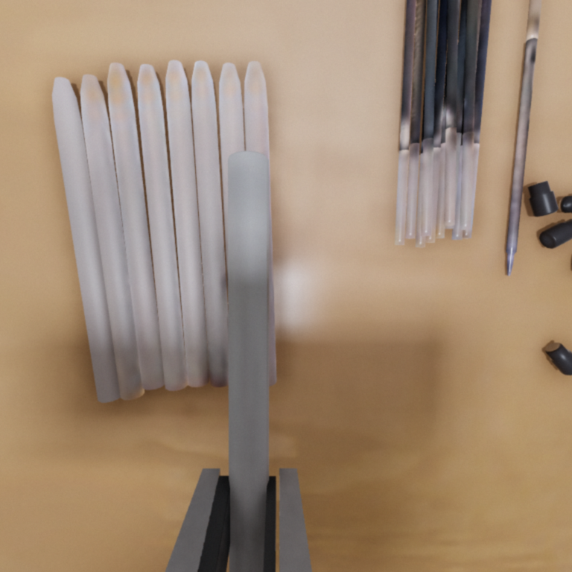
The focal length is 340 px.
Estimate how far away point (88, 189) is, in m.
0.130
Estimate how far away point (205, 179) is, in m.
0.128
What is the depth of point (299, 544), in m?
0.062
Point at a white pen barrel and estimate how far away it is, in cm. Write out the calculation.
Pixel: (111, 212)
Edges: (89, 74), (132, 399)
Span in pixels = sqrt((132 - 89)**2 + (399 - 74)**2) = 328 px
True span ~ 12.3 cm
Depth = focal length * true span / span in pixels = 340 * 12.3 / 328 = 12.8 cm
